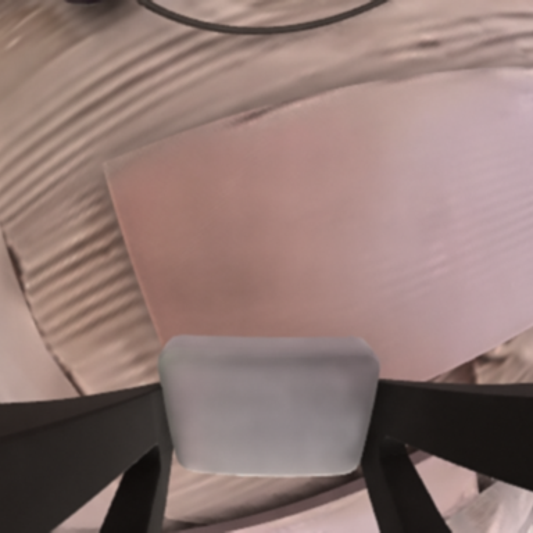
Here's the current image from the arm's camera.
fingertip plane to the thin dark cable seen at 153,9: 0.036 m
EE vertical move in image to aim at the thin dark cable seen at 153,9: up
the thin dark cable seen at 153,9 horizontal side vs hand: left
